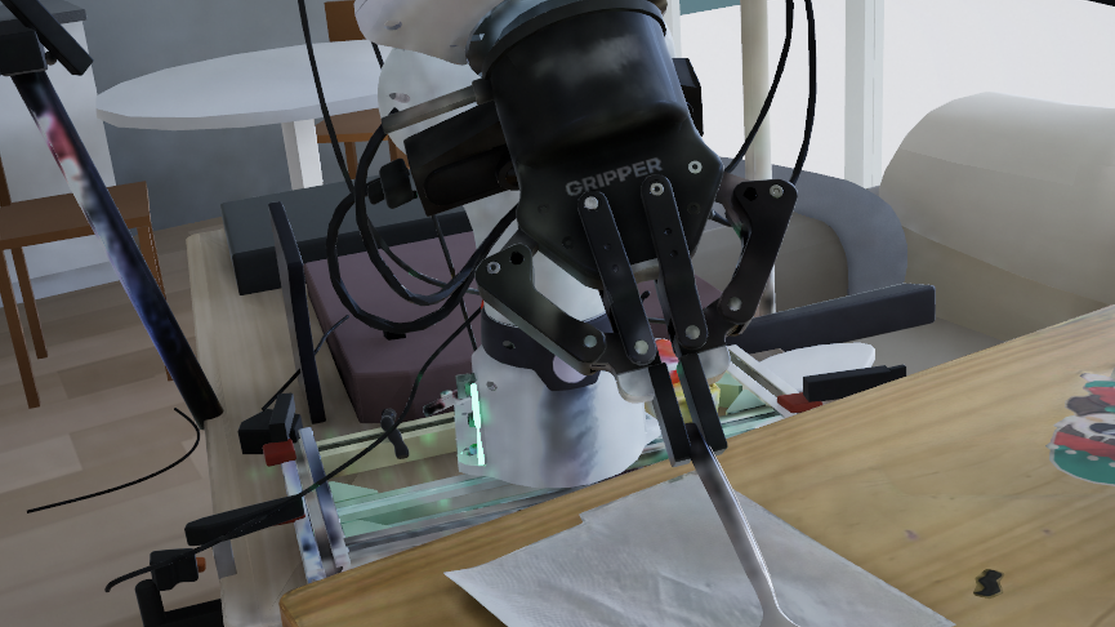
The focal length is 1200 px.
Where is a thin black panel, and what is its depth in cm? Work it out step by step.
Position in the image: (284, 245)
Edge pixels: (279, 201), (316, 422)
Apparent size = sqrt((316 - 279)^2 + (422 - 201)^2) = 224 px
True size ≈ 24.4 cm
Depth = focal length * true size / apparent size = 1200 * 24.4 / 224 = 130.7 cm
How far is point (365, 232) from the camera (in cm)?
52.4
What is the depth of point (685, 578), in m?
0.515
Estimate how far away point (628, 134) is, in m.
0.473
